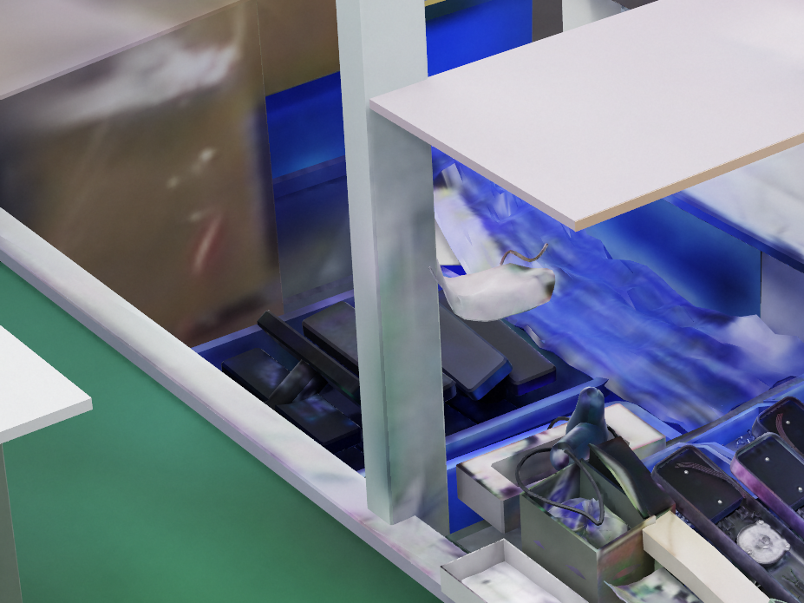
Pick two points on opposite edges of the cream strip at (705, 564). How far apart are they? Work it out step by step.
Real size ≈ 4.4 cm
Edge pixels: (687, 586), (718, 551)
Size in pixels = √((718 - 687)² + (586 - 551)²) = 47 px
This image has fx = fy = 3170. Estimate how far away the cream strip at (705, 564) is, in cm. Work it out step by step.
Depth = focal length × real size / size in pixels = 3170 × 4.4 / 47 = 296.8 cm
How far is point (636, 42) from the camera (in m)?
2.958
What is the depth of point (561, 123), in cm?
280.9
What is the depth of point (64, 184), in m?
4.000
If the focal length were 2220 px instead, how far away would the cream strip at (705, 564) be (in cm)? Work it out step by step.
Depth = focal length × real size / size in pixels = 2220 × 4.4 / 47 = 207.8 cm
